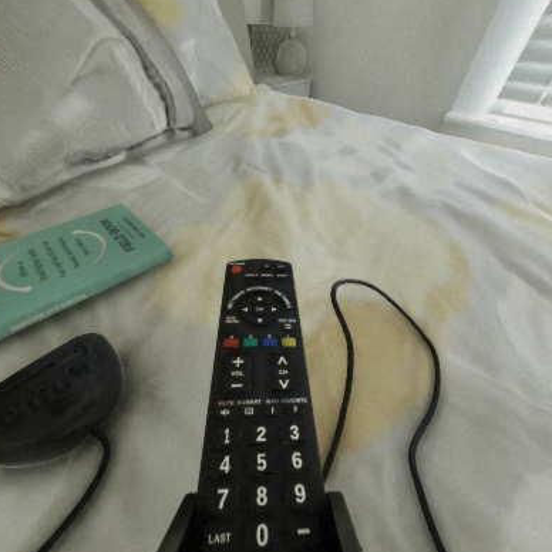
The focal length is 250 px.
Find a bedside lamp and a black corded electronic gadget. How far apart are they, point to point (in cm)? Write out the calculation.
Bedside lamp: pixel (295, 14), depth: about 102.0 cm
Black corded electronic gadget: pixel (17, 406), depth: about 17.4 cm
Gap in the image plane: about 126.5 cm
Depth gap = 102.0 - 17.4 = 84.6 cm
Straight-line distance = sqrt(gap in the image plane^2 + depth gap^2) = sqrt(126.5^2 + 84.6^2) = 152.2 cm
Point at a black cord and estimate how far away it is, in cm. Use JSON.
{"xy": [329, 461], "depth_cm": 18.6}
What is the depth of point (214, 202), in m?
0.440
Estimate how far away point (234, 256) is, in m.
0.344
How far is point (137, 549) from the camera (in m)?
0.156
